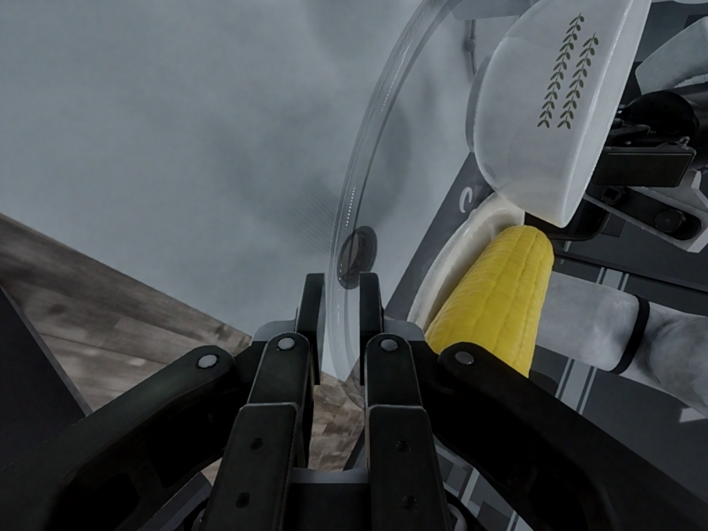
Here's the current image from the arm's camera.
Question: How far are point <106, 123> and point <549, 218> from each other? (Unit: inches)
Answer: Approx. 7.6 inches.

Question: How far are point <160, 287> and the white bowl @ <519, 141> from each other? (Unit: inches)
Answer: Approx. 7.4 inches.

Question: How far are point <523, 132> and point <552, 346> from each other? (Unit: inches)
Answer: Approx. 16.9 inches.

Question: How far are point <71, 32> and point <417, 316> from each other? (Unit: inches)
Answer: Approx. 6.9 inches.

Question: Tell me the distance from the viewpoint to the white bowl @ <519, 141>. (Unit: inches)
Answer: Approx. 4.9 inches.

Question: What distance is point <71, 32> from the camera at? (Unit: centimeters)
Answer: Approx. 12.7 centimeters.

